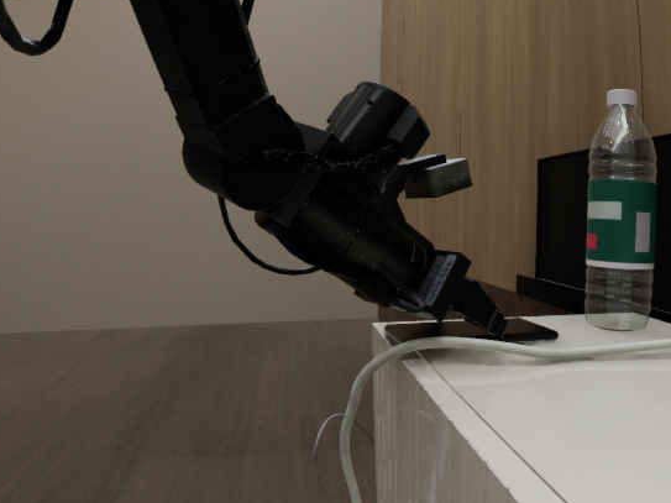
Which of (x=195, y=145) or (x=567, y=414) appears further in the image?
(x=195, y=145)

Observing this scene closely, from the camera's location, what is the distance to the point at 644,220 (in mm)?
423

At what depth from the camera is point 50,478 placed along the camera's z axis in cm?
102.1

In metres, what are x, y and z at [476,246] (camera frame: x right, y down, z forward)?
(0.356, -0.015, 1.307)

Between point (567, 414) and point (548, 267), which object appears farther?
point (548, 267)

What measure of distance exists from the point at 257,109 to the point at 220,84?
0.03 m

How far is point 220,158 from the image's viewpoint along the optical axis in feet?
0.89

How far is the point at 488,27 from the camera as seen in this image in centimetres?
119.8

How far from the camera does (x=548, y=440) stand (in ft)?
0.71

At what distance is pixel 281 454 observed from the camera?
46.21 inches

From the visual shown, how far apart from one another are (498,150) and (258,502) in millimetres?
916

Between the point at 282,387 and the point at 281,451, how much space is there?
50.7cm

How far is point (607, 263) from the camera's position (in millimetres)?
438

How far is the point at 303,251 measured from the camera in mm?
349

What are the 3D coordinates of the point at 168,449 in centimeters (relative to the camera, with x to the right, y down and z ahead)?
(-42.9, 47.0, 120.6)

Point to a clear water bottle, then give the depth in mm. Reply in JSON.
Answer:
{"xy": [634, 156], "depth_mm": 421}

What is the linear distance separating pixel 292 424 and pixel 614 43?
1.17 m

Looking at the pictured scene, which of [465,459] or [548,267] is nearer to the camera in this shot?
[465,459]
